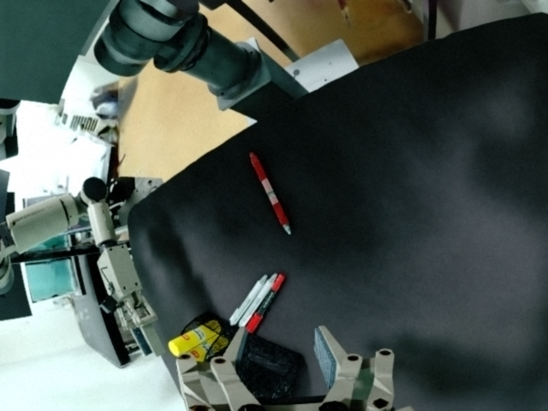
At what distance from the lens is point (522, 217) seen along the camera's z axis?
18.7cm

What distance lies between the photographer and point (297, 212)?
0.355 m

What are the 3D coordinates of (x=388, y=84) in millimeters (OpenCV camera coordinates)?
(158, -168, 276)

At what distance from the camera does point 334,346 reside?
124 millimetres

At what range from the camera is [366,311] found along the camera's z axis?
30.1 cm

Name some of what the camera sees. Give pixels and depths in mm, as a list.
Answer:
- yellow glue stick (199, 333): 399 mm
- black mesh pen holder (258, 372): 386 mm
- translucent pen (259, 287): 381 mm
- red marker (258, 318): 383 mm
- red retractable pen (260, 170): 373 mm

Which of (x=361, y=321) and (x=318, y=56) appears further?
(x=318, y=56)

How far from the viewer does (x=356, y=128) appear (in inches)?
11.99

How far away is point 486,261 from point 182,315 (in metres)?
0.616

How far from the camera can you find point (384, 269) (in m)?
0.290

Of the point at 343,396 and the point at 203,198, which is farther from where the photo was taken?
the point at 203,198

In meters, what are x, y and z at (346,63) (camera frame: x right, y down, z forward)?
(0.259, -0.507, 0.726)

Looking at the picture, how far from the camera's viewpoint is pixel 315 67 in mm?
787

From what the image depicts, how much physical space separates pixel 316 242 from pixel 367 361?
24.3 centimetres

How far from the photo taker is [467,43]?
20.4 cm

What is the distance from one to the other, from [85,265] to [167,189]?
99.9cm

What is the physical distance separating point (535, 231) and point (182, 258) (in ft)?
2.101

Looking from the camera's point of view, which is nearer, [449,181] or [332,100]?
[449,181]
